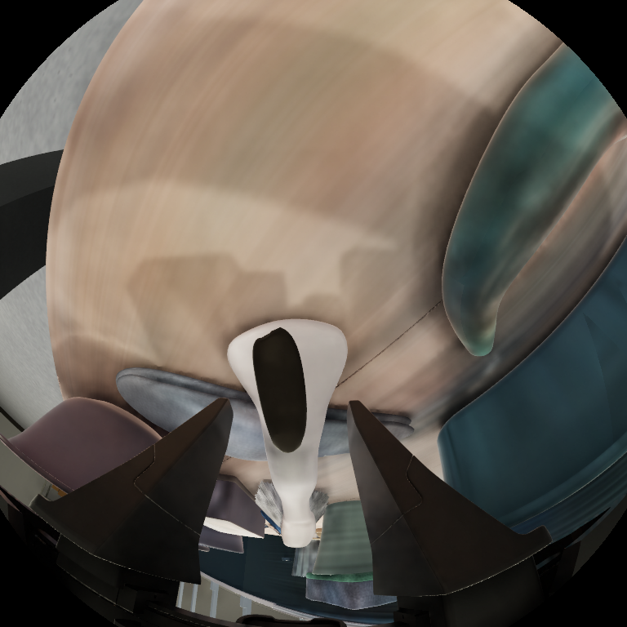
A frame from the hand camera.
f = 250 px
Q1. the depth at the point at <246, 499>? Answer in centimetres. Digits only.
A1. 19.0

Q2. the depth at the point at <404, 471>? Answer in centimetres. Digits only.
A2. 5.0

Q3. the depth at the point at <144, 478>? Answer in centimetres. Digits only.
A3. 4.2

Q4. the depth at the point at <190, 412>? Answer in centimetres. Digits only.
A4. 10.8

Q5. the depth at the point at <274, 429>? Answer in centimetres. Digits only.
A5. 8.2

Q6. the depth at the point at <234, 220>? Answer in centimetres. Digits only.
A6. 6.7

